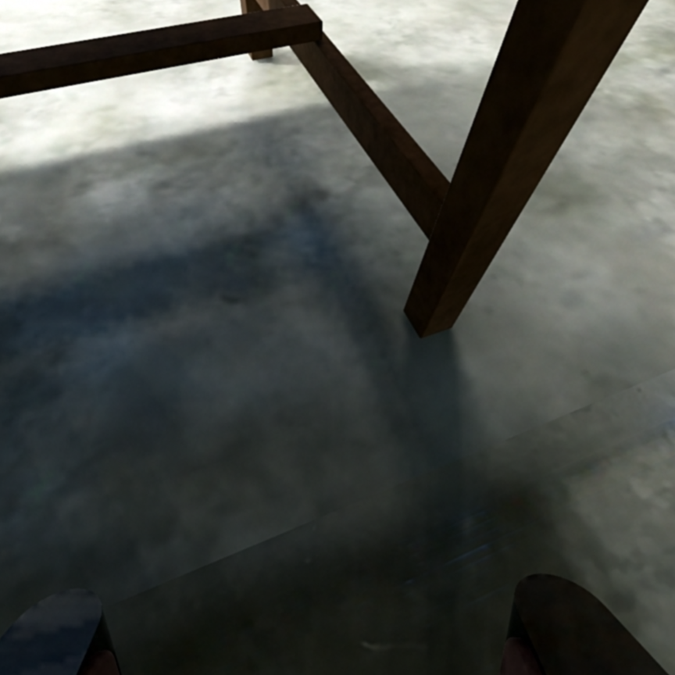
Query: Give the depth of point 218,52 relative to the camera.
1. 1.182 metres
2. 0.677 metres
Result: 2. 0.677 metres
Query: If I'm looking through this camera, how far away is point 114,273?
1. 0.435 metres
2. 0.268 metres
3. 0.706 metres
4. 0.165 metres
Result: 3. 0.706 metres
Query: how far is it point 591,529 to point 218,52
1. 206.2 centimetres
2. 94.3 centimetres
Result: 2. 94.3 centimetres
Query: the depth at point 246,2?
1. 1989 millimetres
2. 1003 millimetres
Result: 2. 1003 millimetres
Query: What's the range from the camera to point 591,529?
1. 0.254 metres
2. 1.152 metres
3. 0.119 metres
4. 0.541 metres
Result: 4. 0.541 metres
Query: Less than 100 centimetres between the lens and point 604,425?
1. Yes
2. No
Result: 1. Yes
